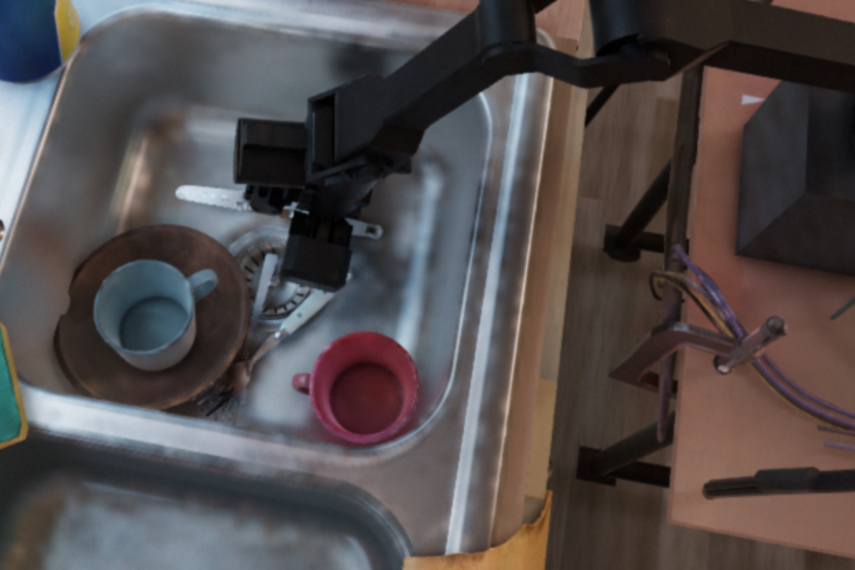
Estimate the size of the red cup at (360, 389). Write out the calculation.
Physical span ≈ 10.1 cm
Opposite edges: (322, 423), (406, 350)
Span in the image = √((406 - 322)² + (423 - 350)²) = 111 px
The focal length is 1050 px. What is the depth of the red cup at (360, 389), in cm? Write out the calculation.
Depth = focal length × physical span / span in the image = 1050 × 10.1 / 111 = 95.5 cm
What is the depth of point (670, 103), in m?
1.945
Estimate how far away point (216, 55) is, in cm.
103.6
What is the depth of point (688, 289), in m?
0.984
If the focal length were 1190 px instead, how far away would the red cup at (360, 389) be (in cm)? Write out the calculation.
Depth = focal length × physical span / span in the image = 1190 × 10.1 / 111 = 108.3 cm
